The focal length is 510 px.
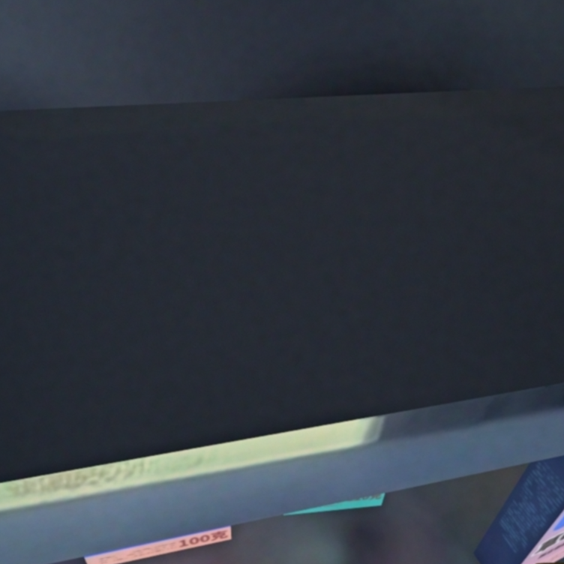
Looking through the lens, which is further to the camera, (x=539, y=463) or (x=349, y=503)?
(x=349, y=503)

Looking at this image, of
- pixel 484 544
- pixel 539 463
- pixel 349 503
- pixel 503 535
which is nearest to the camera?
pixel 539 463

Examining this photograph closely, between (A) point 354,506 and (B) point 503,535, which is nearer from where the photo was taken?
(B) point 503,535

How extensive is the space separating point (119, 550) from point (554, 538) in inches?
10.76

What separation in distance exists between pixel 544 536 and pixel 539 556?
43 mm

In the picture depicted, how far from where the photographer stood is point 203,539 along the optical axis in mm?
354

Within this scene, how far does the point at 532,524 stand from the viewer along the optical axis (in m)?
0.298

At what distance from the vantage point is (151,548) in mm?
345

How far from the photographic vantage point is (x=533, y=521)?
0.296 metres

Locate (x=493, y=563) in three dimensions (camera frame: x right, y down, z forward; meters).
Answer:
(0.141, 0.188, 0.343)

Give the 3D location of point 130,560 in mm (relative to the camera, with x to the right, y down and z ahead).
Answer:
(-103, 190, 349)

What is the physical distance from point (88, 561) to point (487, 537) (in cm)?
26.5

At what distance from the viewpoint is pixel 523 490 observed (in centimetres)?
29.8

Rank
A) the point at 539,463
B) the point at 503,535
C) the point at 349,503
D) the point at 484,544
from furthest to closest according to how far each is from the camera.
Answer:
the point at 349,503 → the point at 484,544 → the point at 503,535 → the point at 539,463

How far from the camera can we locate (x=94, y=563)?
1.116ft

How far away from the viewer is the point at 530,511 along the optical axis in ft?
0.974

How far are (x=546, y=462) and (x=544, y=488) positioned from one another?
18mm

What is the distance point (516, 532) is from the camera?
313 millimetres

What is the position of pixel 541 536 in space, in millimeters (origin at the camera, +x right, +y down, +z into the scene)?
(149, 146, 293)

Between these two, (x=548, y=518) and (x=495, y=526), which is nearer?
(x=548, y=518)

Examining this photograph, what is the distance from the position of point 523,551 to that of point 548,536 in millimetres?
21

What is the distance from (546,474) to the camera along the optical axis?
0.279 m
